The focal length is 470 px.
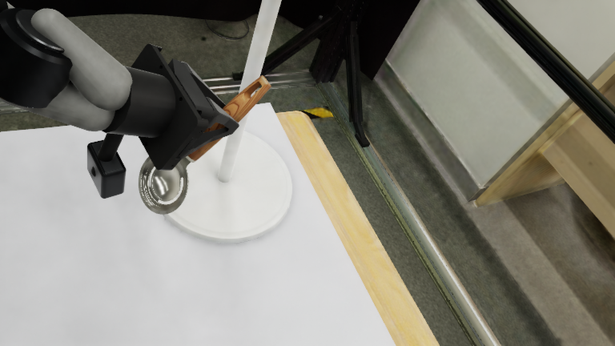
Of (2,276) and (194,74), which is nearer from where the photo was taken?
(194,74)

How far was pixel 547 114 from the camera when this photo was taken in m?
1.428

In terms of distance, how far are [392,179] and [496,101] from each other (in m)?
0.435

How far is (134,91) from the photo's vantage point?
1.209ft

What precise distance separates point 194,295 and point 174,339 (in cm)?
5.7

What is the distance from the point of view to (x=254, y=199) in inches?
26.92

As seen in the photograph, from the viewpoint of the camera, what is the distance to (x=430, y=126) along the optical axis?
1.844m

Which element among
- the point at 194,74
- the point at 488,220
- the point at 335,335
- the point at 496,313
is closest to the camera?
the point at 194,74

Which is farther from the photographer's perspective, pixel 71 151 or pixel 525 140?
pixel 525 140

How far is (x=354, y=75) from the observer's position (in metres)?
1.691

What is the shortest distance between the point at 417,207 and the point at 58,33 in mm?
1443

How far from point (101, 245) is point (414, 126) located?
1.536 metres

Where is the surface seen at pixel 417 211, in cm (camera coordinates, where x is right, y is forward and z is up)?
(38.3, 162.7, -13.5)

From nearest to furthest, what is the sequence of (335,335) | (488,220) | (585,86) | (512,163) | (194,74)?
(194,74) → (335,335) → (585,86) → (512,163) → (488,220)

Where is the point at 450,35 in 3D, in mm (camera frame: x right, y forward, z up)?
(521, 1703, 500)

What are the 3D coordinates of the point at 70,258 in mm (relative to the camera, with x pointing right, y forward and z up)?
(-285, 561, -102)

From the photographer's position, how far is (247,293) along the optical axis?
602 millimetres

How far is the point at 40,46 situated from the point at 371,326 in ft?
1.648

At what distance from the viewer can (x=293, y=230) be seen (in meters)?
0.685

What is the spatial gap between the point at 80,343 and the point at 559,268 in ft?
5.380

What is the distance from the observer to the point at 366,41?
1.944 meters

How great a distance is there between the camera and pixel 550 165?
1.693 metres

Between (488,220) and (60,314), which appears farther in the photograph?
(488,220)
